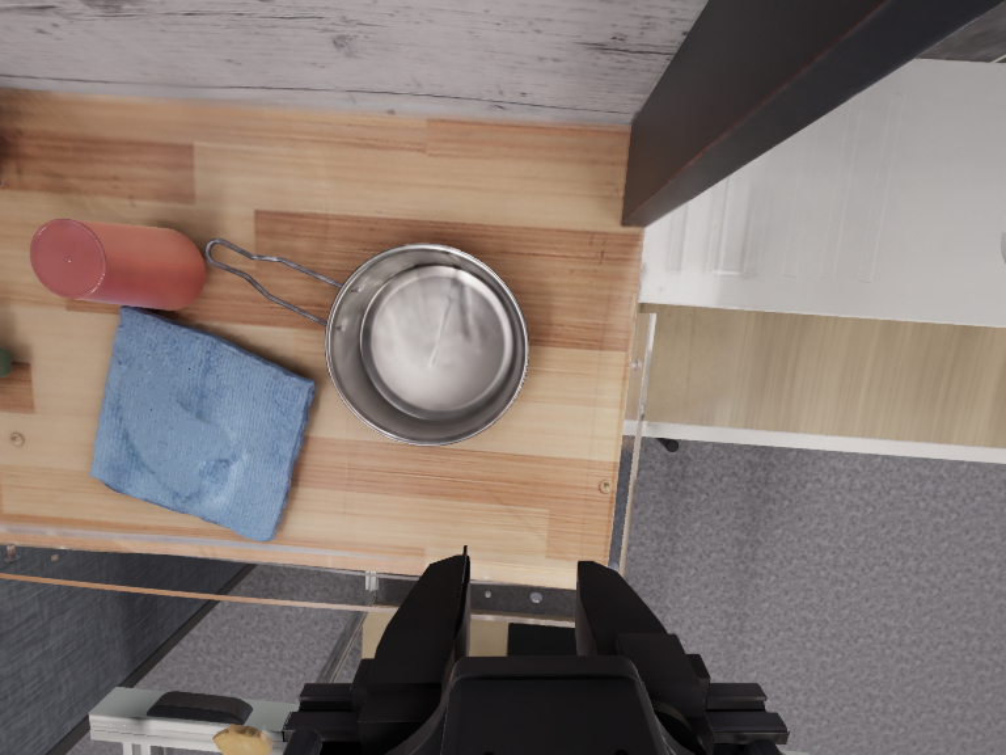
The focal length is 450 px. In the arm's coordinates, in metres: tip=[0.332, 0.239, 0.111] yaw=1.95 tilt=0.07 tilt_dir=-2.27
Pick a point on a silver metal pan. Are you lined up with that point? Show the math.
Silver metal pan: at (410, 344)
Going straight down, the gripper lands at: (520, 458)
Error right in the picture ≈ -0.059 m
Error up in the picture ≈ 0.063 m
Picture right, in the arm's axes = (cos(yaw), sin(yaw)) = (cos(1.95), sin(1.95)) = (-0.370, 0.929)
Picture up, in the arm's axes = (-sin(yaw), cos(yaw)) = (-0.929, -0.370)
Move = error right · picture right + error up · picture up = -0.059 · (-0.370, 0.929) + 0.063 · (-0.929, -0.370) = (-0.037, -0.078) m
New position = tip + move = (0.332, 0.239) + (-0.037, -0.078) = (0.295, 0.161) m
Distance to move = √((-0.037)² + (-0.078)²) = 0.086 m
Lined up (within 0.02 m)? 0.086 ≥ 0.02, so no
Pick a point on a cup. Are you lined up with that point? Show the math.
Cup: at (165, 273)
Going straight down, the gripper lands at: (520, 458)
Error right in the picture ≈ -0.171 m
Error up in the picture ≈ 0.098 m
Picture right, in the arm's axes = (cos(yaw), sin(yaw)) = (cos(1.95), sin(1.95)) = (-0.370, 0.929)
Picture up, in the arm's axes = (-sin(yaw), cos(yaw)) = (-0.929, -0.370)
Move = error right · picture right + error up · picture up = -0.171 · (-0.370, 0.929) + 0.098 · (-0.929, -0.370) = (-0.028, -0.195) m
New position = tip + move = (0.332, 0.239) + (-0.028, -0.195) = (0.304, 0.044) m
Distance to move = √((-0.028)² + (-0.195)²) = 0.197 m
Lined up (within 0.02 m)? 0.197 ≥ 0.02, so no
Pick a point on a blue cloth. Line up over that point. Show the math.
Blue cloth: at (231, 458)
Going straight down, the gripper lands at: (520, 458)
Error right in the picture ≈ -0.158 m
Error up in the picture ≈ 0.001 m
Picture right, in the arm's axes = (cos(yaw), sin(yaw)) = (cos(1.95), sin(1.95)) = (-0.370, 0.929)
Picture up, in the arm's axes = (-sin(yaw), cos(yaw)) = (-0.929, -0.370)
Move = error right · picture right + error up · picture up = -0.158 · (-0.370, 0.929) + 0.001 · (-0.929, -0.370) = (0.058, -0.147) m
New position = tip + move = (0.332, 0.239) + (0.058, -0.147) = (0.390, 0.092) m
Distance to move = √(0.058² + (-0.147)²) = 0.158 m
Already lined up (within 0.02 m)? 0.158 ≥ 0.02, so no
